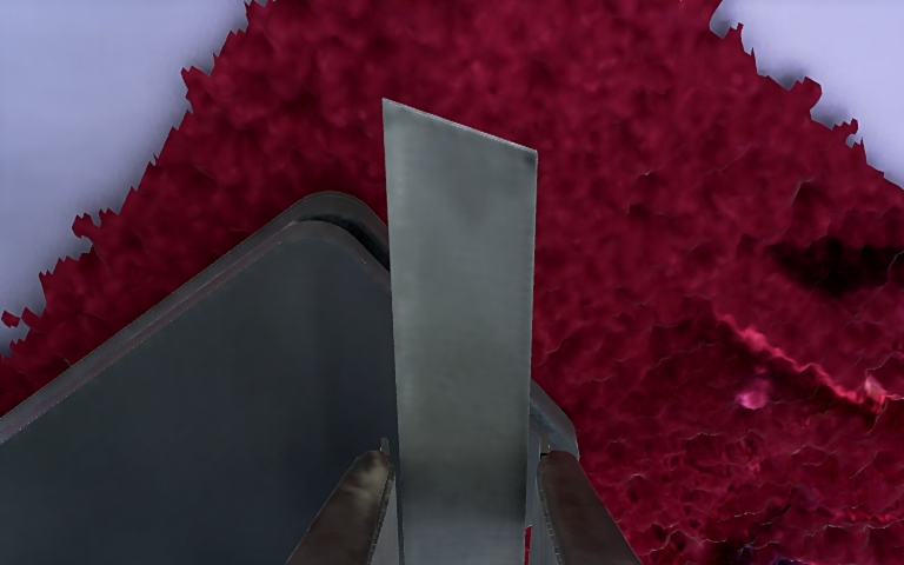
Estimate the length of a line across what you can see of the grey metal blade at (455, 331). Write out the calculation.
True size ≈ 1.5 cm
Opposite edges: (393, 331), (531, 331)
Size in pixels = 531 - 393 = 138 px
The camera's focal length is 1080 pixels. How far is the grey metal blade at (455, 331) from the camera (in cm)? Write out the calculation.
Distance = focal length * true size / size in pixels = 1080 * 1.5 / 138 = 11.7 cm
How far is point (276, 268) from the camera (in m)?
0.162
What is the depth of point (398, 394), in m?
0.125
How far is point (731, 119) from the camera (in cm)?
16.5
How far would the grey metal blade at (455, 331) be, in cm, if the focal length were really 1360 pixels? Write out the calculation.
Distance = focal length * true size / size in pixels = 1360 * 1.5 / 138 = 14.8 cm
